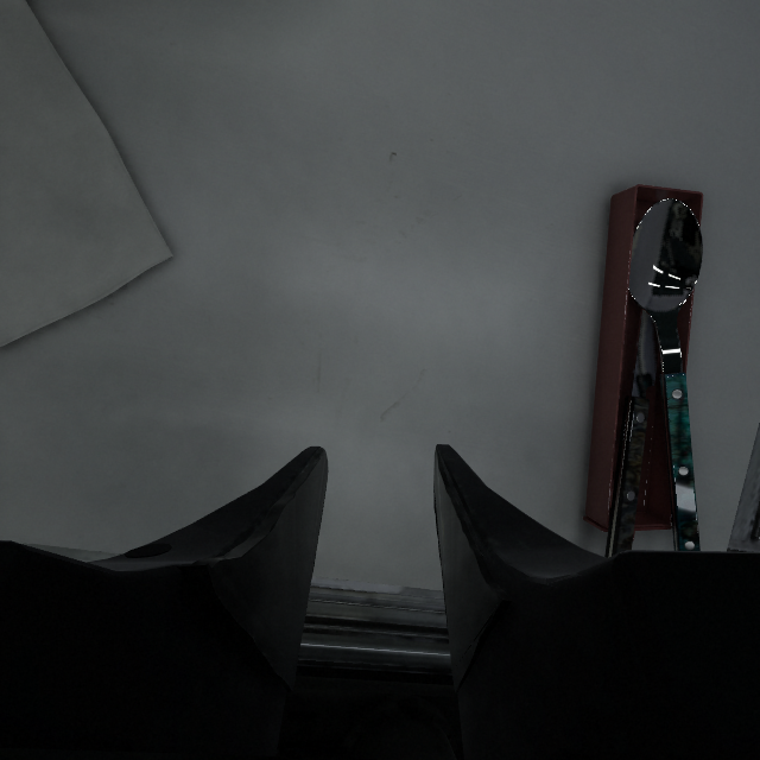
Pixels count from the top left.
Query: What about the brown handled utensil at [624, 498], within 300 mm of the jaw tips?
Result: Yes
Query: From the camera, how far is the teal handled spoon at [671, 245] (millimetres)?
Result: 293 mm
Query: Robot self-check: advance 62 mm in gripper direction; still short of the surface at [103, 529]?
Result: No
Query: Estimate the distance between the camera and the surface at [328, 20]. Measure in millimetres.
Result: 263 mm
